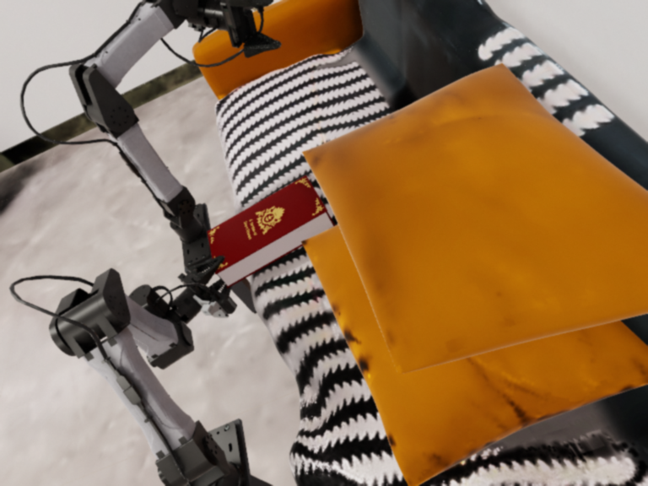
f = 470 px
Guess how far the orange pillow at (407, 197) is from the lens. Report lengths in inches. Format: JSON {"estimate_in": 23.1}
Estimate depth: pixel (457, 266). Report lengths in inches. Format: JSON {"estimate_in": 19.9}
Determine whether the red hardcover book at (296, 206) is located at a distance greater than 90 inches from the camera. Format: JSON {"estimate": false}
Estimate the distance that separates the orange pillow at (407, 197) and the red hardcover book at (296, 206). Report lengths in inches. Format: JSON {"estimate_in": 19.7}
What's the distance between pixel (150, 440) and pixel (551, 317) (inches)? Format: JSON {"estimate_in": 23.1}
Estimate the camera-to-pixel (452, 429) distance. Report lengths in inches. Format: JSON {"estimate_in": 24.5}
